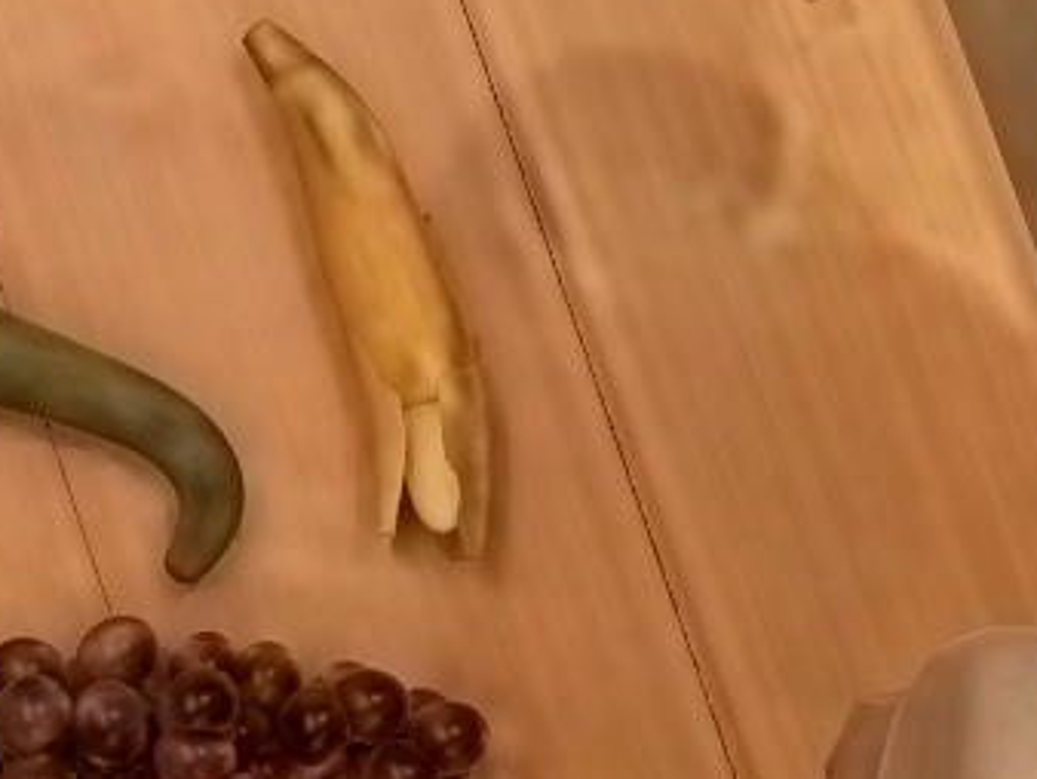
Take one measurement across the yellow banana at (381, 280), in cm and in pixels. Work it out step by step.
Real span ~ 14.3 cm
Edges: (320, 58), (459, 560)
Apparent span = sqrt((459 - 320)**2 + (560 - 58)**2) = 521 px
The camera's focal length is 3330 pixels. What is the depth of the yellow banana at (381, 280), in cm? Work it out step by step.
Depth = focal length * real span / apparent span = 3330 * 14.3 / 521 = 91.4 cm
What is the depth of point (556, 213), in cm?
95.5
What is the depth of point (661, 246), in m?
0.962
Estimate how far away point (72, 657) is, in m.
0.887
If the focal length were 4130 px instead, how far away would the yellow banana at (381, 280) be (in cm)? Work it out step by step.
Depth = focal length * real span / apparent span = 4130 * 14.3 / 521 = 113.4 cm
